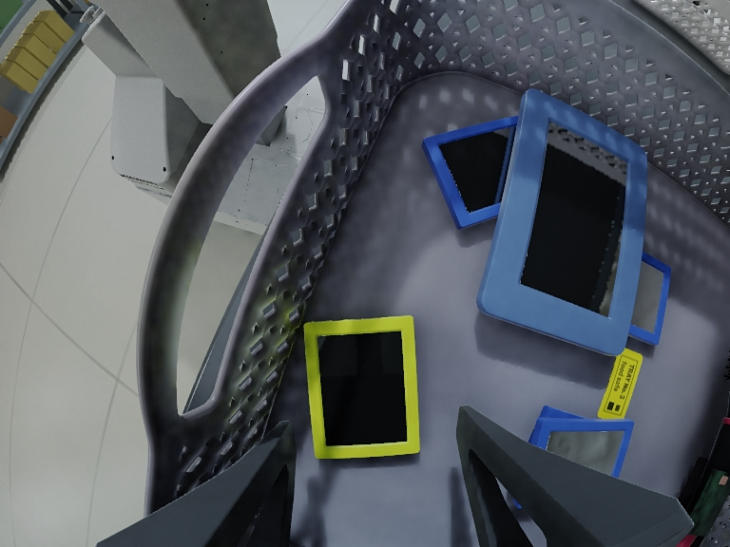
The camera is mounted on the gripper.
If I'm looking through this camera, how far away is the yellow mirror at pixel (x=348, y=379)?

I'd estimate 12.4 cm.

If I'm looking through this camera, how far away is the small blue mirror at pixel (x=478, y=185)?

I'd estimate 13.2 cm.

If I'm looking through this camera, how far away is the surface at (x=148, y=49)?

I'd estimate 38.7 cm.

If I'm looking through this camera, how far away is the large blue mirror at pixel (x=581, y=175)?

I'd estimate 12.6 cm.

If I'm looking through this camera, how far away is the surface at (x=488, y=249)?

I'd estimate 13.5 cm.

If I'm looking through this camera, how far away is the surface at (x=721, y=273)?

I'd estimate 13.4 cm.

